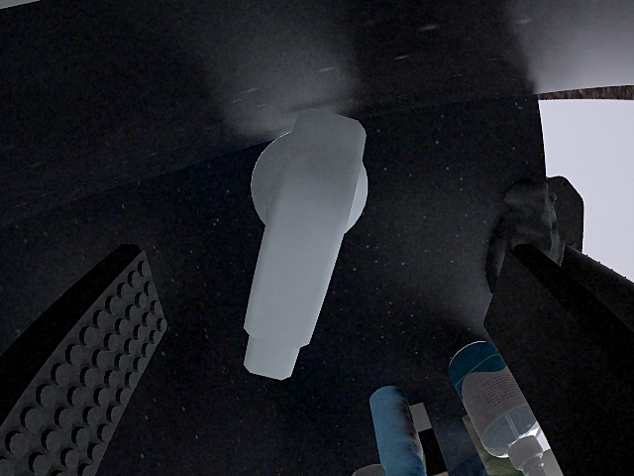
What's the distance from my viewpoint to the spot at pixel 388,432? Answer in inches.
About 10.5 in

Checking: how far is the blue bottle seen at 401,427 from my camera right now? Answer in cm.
About 26.7 cm

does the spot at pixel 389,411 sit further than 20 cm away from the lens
Yep

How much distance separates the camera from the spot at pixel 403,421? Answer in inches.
About 10.8 in

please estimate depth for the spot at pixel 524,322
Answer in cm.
About 4.8 cm

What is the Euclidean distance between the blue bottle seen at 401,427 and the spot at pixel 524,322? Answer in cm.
About 28.6 cm

